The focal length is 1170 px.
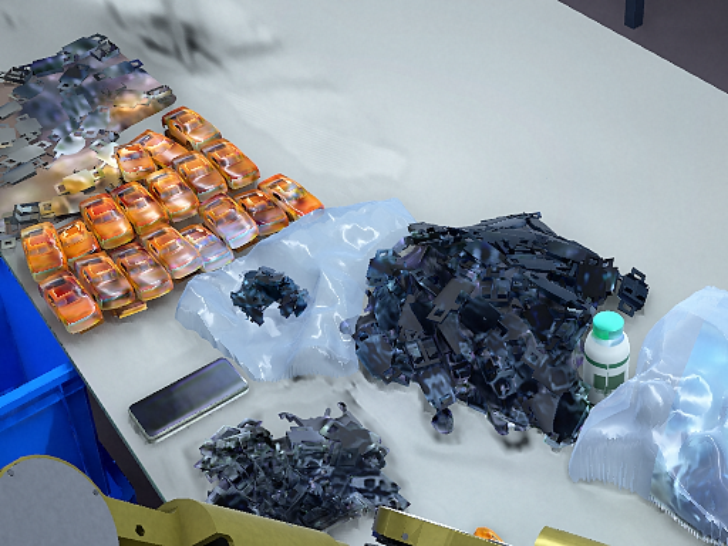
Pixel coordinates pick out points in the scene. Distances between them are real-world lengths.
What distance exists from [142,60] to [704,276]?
1.231 m

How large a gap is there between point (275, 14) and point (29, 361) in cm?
89.2

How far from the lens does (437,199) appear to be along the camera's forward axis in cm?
194.2

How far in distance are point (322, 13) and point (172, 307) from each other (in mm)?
911

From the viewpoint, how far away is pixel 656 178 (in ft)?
6.326

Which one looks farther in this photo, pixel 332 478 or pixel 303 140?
pixel 303 140

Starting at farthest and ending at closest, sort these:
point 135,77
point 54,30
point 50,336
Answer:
1. point 54,30
2. point 135,77
3. point 50,336

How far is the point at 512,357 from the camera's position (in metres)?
1.559

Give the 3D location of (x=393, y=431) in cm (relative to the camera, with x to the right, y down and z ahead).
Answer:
(3.9, 21.3, 157.1)

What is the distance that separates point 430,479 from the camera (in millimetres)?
1503

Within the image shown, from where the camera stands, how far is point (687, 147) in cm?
198.4

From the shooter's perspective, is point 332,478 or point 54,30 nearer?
point 332,478

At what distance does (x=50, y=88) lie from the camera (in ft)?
7.590

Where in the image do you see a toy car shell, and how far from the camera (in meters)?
(221,204), 1.899 meters

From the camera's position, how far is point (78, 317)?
1.743 metres

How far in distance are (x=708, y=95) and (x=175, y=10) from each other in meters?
1.140

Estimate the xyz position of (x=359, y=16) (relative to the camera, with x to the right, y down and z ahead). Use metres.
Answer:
(-0.010, -0.533, 2.433)

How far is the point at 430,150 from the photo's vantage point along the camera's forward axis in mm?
2050
